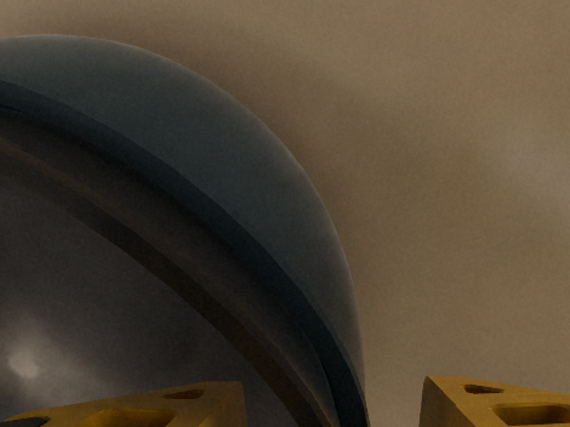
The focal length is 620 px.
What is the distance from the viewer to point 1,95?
0.064 metres

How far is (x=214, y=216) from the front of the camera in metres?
0.067

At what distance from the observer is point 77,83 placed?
0.070 metres

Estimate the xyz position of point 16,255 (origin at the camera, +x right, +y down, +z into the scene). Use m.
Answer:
(-0.055, 0.007, 0.118)

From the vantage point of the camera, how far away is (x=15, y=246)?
116 mm

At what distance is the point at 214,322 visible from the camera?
60 mm

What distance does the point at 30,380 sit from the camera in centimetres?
13.6

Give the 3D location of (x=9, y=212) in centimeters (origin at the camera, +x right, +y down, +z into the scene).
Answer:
(-5.3, -0.1, 11.0)

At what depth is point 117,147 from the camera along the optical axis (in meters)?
0.065

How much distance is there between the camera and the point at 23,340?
13.2 cm

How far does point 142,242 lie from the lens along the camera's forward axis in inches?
2.23
